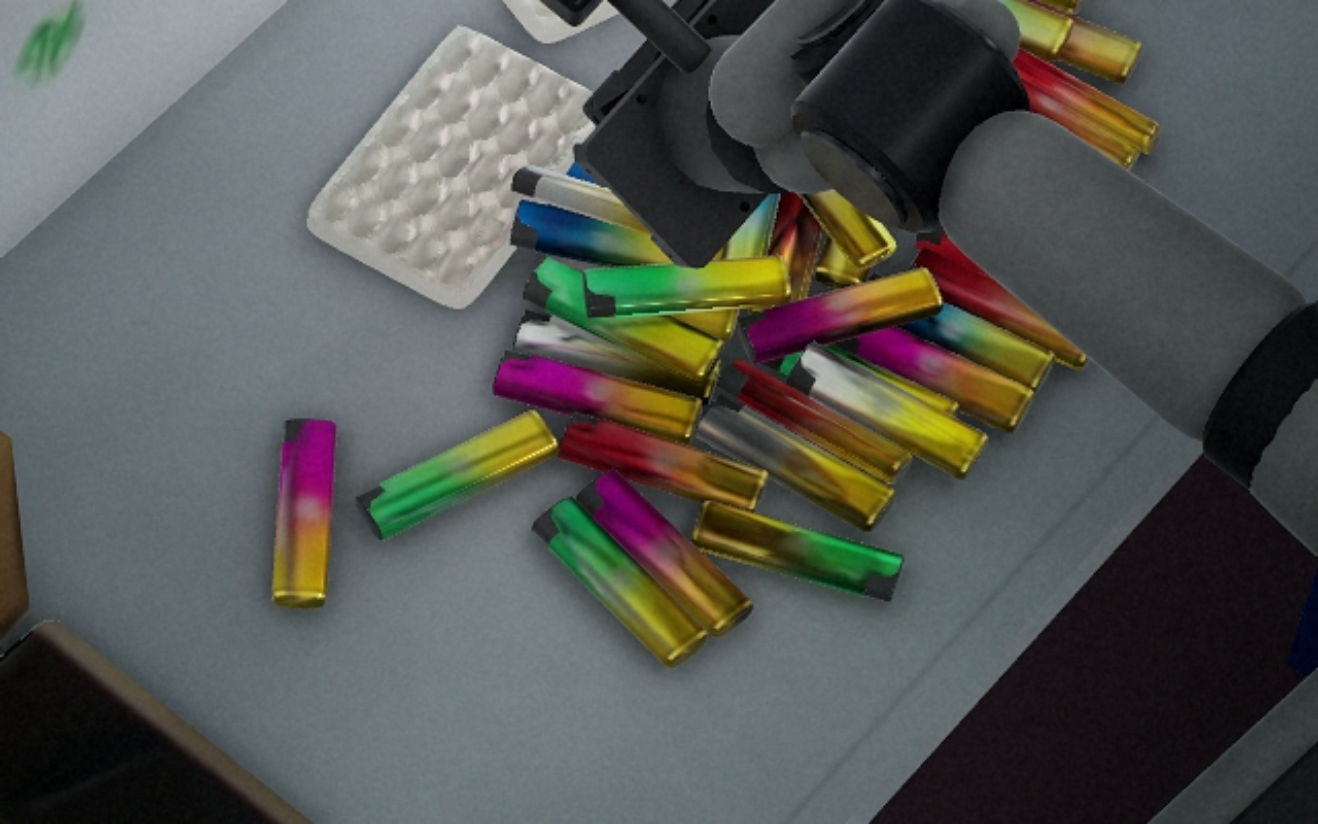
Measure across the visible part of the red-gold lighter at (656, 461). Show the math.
True size ≈ 8.1 cm
Edge pixels: (564, 433), (763, 495)
Size in pixels = sqrt((763 - 564)^2 + (495 - 433)^2) = 208 px
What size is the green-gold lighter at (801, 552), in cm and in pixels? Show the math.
True size ≈ 8.1 cm
Edge pixels: (696, 523), (899, 580)
Size in pixels = sqrt((899 - 696)^2 + (580 - 523)^2) = 211 px
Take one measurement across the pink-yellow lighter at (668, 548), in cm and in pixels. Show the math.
True size ≈ 2.1 cm
Edge pixels: (646, 571), (683, 534)
Size in pixels = sqrt((683 - 646)^2 + (571 - 534)^2) = 52 px
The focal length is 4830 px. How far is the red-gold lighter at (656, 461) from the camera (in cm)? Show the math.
Depth = focal length * true size / size in pixels = 4830 * 8.1 / 208 = 188.1 cm
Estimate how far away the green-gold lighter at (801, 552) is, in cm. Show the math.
Depth = focal length * true size / size in pixels = 4830 * 8.1 / 211 = 185.4 cm
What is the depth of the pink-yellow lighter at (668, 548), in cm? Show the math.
Depth = focal length * true size / size in pixels = 4830 * 2.1 / 52 = 195.1 cm
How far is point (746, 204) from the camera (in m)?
1.78
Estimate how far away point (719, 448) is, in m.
1.88
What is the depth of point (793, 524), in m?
1.86
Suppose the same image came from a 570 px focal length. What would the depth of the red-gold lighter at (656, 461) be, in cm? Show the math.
Depth = focal length * true size / size in pixels = 570 * 8.1 / 208 = 22.2 cm
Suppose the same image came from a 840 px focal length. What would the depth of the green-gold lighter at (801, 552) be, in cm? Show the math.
Depth = focal length * true size / size in pixels = 840 * 8.1 / 211 = 32.2 cm
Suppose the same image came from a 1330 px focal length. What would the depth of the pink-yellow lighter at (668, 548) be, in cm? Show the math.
Depth = focal length * true size / size in pixels = 1330 * 2.1 / 52 = 53.7 cm
